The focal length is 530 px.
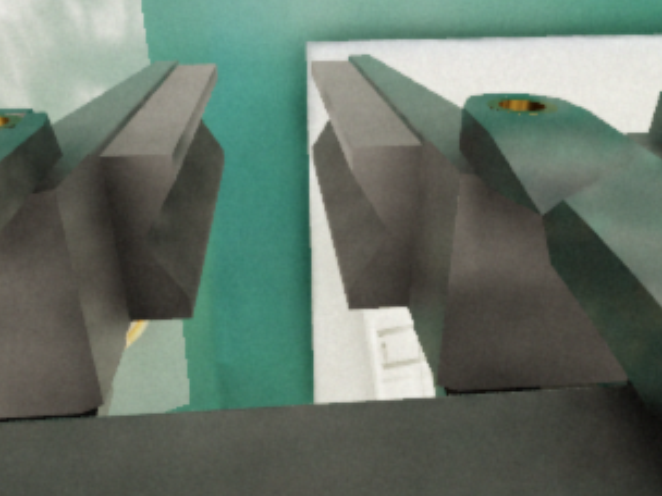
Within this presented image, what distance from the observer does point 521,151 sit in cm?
3.8

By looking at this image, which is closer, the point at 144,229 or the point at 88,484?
the point at 88,484

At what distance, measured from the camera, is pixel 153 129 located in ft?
0.20

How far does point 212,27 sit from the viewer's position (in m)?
0.17

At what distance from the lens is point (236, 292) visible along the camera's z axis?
21.9cm

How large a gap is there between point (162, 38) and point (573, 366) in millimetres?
159

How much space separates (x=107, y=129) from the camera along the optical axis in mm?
58

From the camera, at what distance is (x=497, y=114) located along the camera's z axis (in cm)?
4.5

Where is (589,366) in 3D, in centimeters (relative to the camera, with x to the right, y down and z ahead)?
(2.6, 1.2, 5.6)

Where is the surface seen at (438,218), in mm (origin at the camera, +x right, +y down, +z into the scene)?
(10, -3, 52)

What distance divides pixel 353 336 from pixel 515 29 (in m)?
0.13

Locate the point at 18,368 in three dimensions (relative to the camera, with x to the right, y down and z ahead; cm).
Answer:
(-2.9, 1.1, 4.9)

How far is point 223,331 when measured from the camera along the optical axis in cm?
22.8

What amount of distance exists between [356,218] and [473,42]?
11.9 cm

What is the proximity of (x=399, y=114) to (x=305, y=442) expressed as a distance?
0.05 m

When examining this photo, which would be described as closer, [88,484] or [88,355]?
[88,484]

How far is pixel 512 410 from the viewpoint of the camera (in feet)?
0.07

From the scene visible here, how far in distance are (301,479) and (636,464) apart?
1.2cm

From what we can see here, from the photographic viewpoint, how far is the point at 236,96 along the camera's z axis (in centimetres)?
17.8
